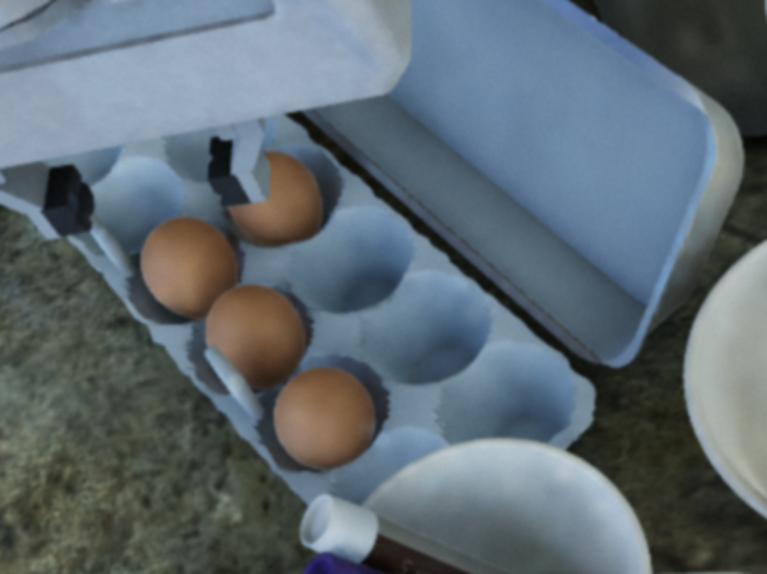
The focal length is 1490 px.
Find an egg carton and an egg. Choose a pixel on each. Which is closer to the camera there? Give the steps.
Egg carton: at (518, 130), depth ≈ 57.4 cm
Egg: at (336, 421), depth ≈ 52.0 cm
Comparison: 52.0 < 57.4
Closer to the camera: egg
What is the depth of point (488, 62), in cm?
58.0
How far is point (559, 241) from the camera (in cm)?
56.6
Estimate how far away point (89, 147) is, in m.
0.443
